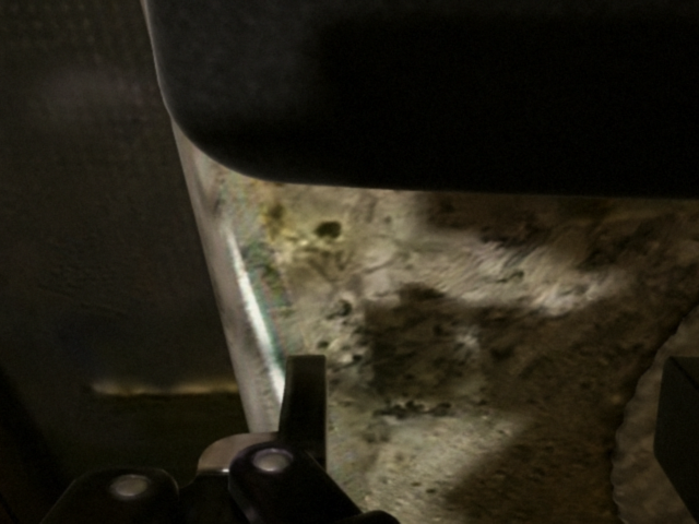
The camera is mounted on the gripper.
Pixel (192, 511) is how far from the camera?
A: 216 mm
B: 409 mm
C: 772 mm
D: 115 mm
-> D
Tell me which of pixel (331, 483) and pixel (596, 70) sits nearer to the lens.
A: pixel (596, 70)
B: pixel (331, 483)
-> B
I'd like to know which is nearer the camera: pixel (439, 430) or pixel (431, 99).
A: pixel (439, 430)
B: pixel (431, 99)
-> B
